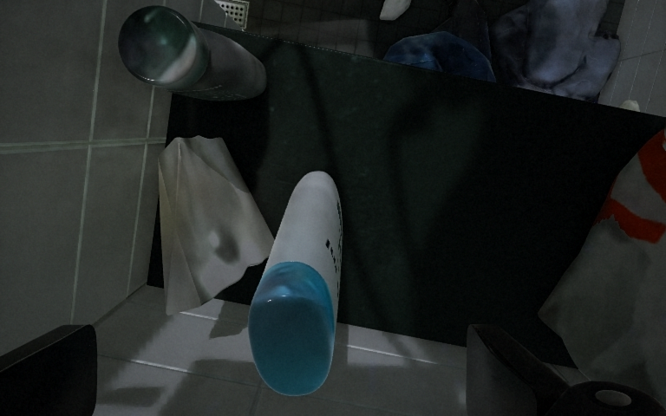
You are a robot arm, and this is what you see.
offset from gripper axis to the white shampoo bottle at (322,248) (inches; use signs: + is left and down): [-0.3, -0.6]
offset from gripper axis to the surface at (115,158) (inches; use signs: + is left and down): [4.7, -2.3]
distance, fingertips to the surface at (587,341) (inches): 10.5
L/R offset from the jaws to the surface at (427,286) (inches; count left as positive): -3.4
